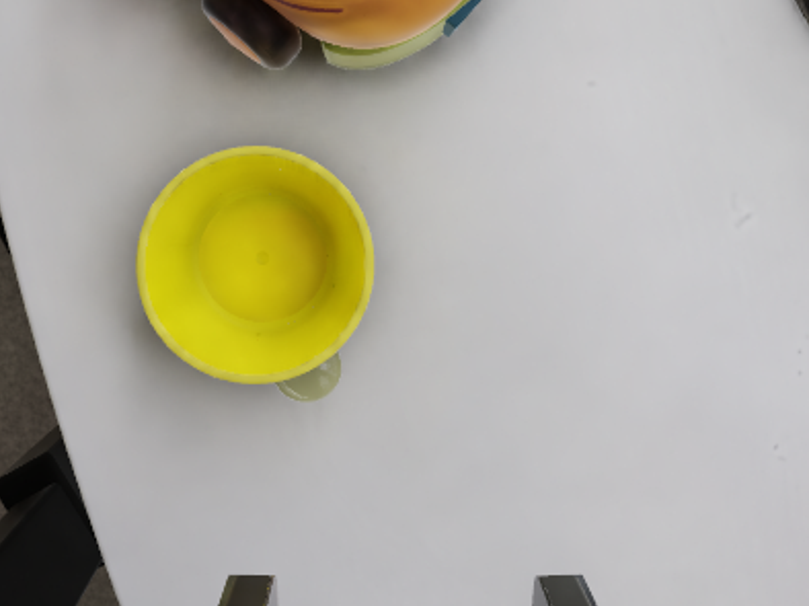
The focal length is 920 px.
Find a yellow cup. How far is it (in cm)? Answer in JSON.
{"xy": [222, 241], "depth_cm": 25.2}
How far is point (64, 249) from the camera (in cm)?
25.2
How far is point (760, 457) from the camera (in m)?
0.27
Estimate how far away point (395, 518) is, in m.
0.27
